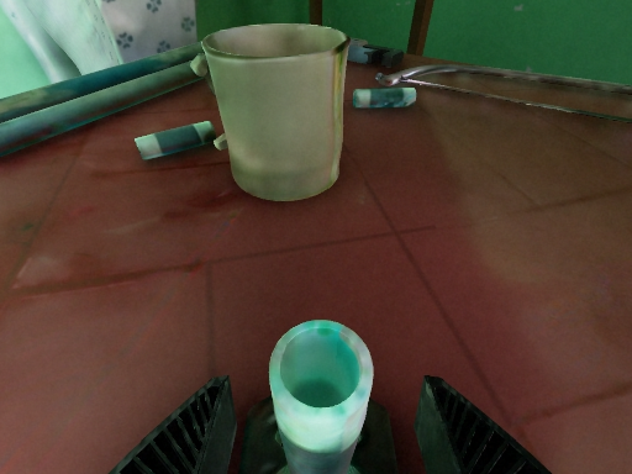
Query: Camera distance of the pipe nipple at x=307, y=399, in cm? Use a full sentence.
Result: The distance from the camera to the pipe nipple at x=307, y=399 is 9.0 centimetres.
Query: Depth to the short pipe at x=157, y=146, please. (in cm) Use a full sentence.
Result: The short pipe at x=157, y=146 appears at a camera distance of 28.4 centimetres.
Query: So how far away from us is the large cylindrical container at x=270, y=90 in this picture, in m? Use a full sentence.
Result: The camera is separated from the large cylindrical container at x=270, y=90 by 0.192 metres.
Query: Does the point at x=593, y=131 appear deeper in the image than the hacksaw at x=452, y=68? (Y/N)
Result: N.
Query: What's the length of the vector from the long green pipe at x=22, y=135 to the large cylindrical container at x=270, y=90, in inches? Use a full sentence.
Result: The large cylindrical container at x=270, y=90 lies at a distance from the long green pipe at x=22, y=135 of about 10.6 inches.
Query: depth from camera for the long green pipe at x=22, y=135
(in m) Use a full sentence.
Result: From where the picture was taken, the long green pipe at x=22, y=135 is about 0.297 metres away.
